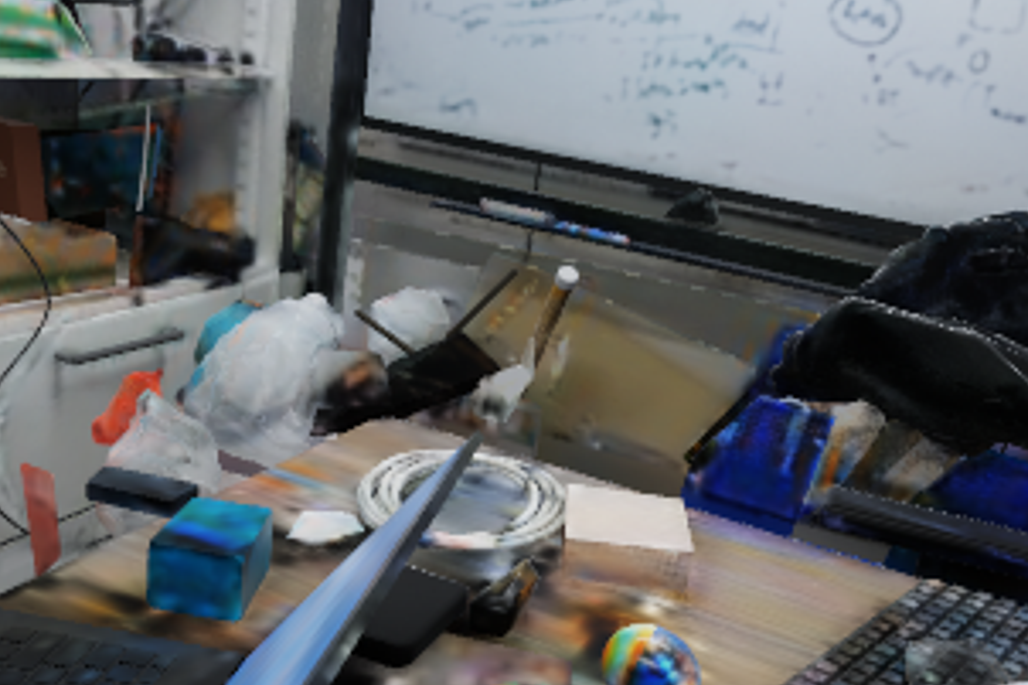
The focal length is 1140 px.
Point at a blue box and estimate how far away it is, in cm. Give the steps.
Pixel: (216, 543)
Endpoints: (150, 548), (268, 567)
Apparent span = √((268 - 150)² + (567 - 548)²) = 120 px
Actual span ≈ 8.0 cm
Distance = focal length · actual span / apparent span = 1140 · 8.0 / 120 = 76.0 cm
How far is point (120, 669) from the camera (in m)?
0.630
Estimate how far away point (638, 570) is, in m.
0.826
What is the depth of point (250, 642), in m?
0.696
